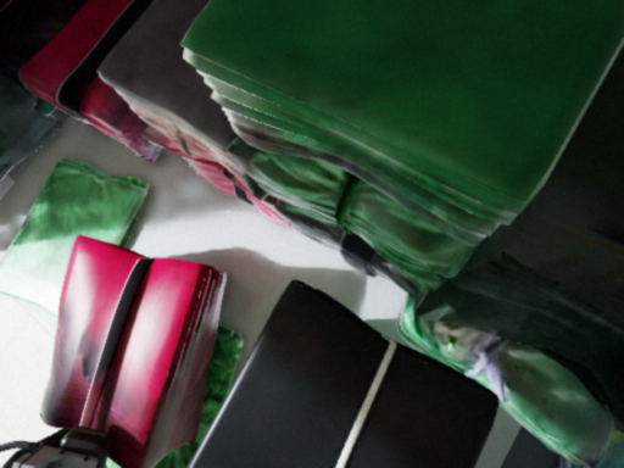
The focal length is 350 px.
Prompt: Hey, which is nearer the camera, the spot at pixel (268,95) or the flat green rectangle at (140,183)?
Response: The spot at pixel (268,95).

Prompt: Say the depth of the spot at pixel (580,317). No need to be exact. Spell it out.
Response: Twenty-six centimetres.

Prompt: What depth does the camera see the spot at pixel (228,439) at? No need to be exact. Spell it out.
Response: Twenty-seven centimetres.

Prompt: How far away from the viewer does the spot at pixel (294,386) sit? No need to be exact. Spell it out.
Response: Twenty-eight centimetres.

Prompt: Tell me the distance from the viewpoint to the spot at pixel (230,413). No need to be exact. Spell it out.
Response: Twenty-eight centimetres.

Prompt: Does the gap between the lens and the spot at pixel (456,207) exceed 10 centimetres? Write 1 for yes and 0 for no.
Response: 1

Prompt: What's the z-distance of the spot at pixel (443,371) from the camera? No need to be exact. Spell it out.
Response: Twenty-six centimetres.

